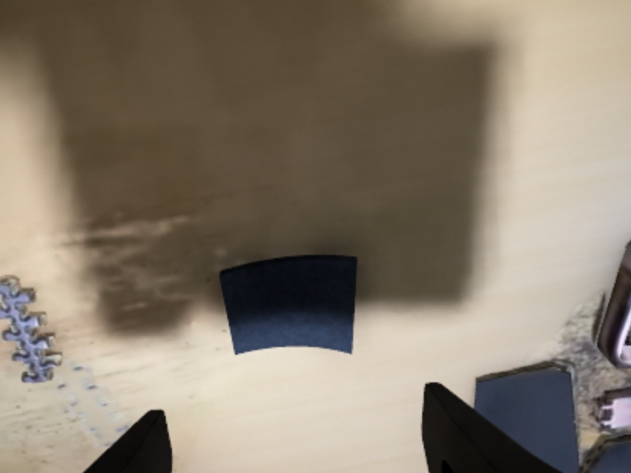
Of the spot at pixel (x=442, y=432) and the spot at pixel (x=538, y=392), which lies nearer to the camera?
the spot at pixel (x=442, y=432)

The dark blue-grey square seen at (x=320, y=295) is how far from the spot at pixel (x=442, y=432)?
59 millimeters

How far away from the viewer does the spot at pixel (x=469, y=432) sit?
86 millimeters

